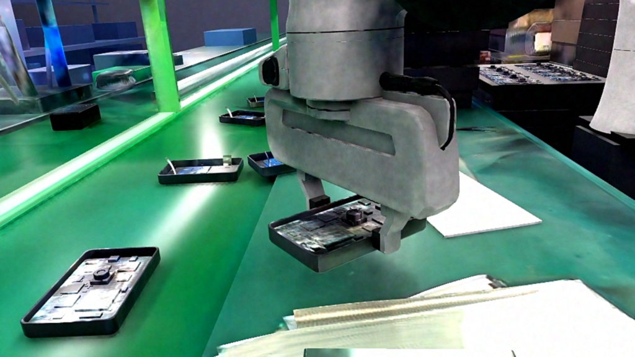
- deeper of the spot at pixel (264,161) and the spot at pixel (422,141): spot at pixel (264,161)
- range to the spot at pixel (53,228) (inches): 22.3
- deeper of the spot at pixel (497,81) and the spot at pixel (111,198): spot at pixel (497,81)
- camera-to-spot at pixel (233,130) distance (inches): 40.1
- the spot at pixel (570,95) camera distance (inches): 44.8
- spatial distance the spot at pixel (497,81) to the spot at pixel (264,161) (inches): 28.8
